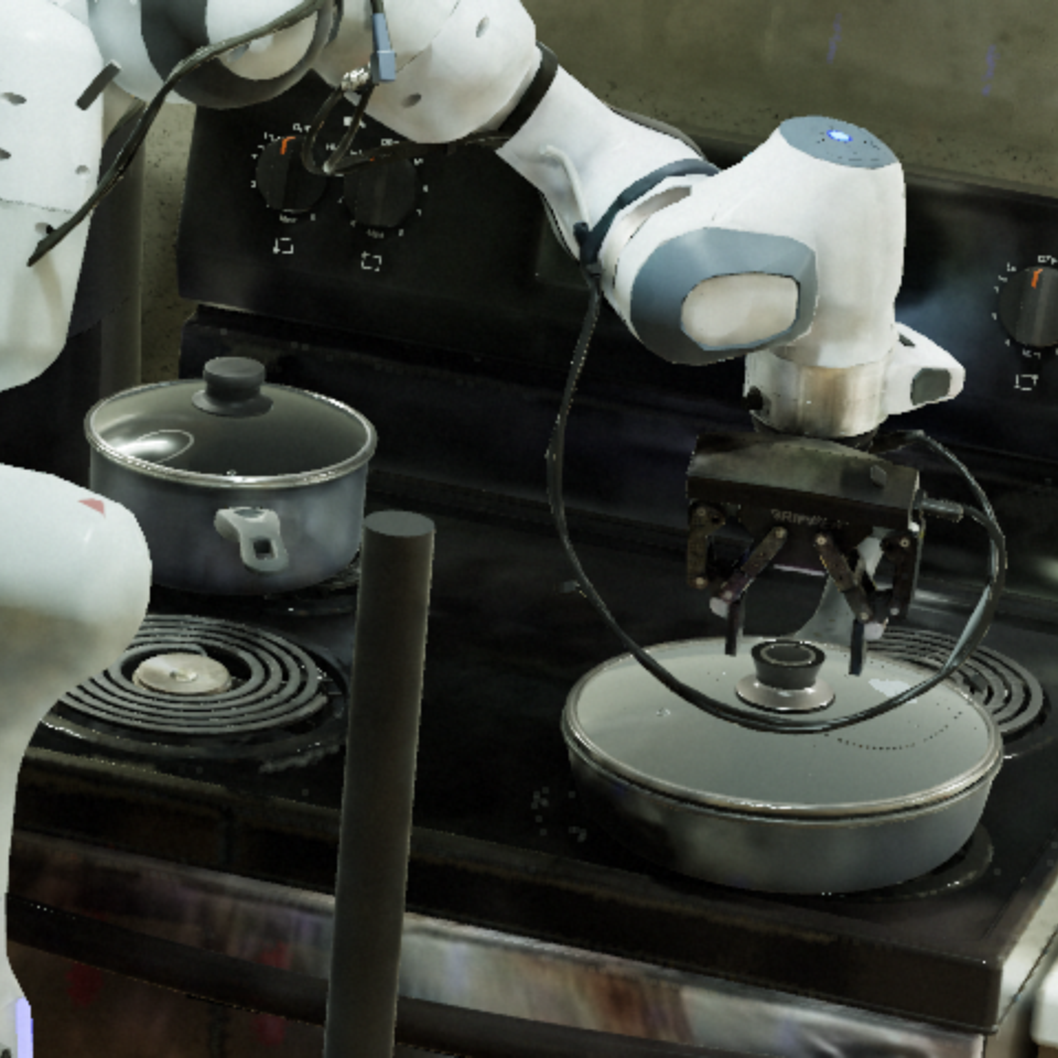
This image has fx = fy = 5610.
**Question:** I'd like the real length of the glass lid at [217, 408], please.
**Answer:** about 0.6 feet

